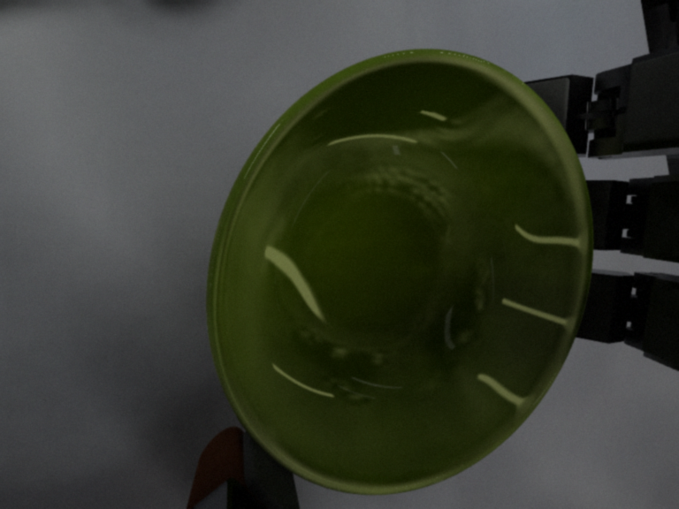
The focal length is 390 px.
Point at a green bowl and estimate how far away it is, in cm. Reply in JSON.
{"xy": [337, 353], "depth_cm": 16.6}
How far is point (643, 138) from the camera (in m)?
0.129
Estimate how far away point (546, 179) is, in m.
0.156
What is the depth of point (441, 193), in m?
0.173
